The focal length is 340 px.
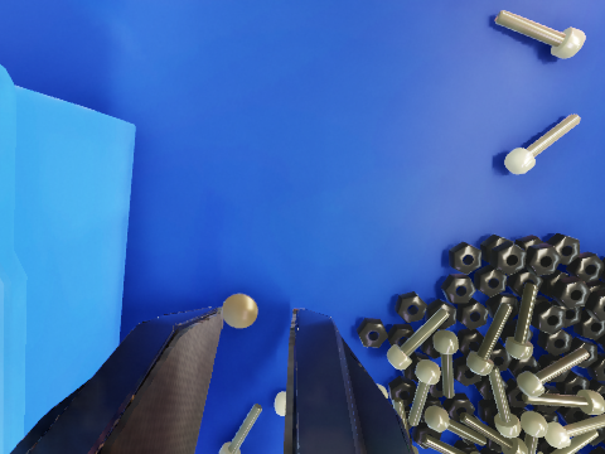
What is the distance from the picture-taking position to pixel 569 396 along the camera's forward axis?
9.7 cm

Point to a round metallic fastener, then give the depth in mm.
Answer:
(247, 309), 94 mm

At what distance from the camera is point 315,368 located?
4.8 cm

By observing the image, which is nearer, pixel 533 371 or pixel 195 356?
pixel 195 356

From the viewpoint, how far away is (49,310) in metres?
0.061

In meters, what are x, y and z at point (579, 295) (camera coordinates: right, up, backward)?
(0.072, -0.018, -0.091)

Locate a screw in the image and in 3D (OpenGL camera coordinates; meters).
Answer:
(512, 444), at (0.059, -0.062, -0.099)

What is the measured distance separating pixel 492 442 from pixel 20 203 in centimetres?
13.0

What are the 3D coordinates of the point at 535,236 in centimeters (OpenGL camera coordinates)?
(6.1, -0.3, -9.2)

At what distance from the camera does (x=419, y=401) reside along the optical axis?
0.096 metres

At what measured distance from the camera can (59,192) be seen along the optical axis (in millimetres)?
59

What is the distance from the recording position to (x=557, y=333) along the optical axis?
9.6 centimetres

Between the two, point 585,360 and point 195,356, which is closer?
point 195,356

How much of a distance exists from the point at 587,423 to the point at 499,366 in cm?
3.0

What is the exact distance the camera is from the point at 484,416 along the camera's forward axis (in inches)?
3.98

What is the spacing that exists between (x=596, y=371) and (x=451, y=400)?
41mm

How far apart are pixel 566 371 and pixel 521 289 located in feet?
0.096

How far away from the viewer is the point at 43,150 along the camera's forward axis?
0.053m
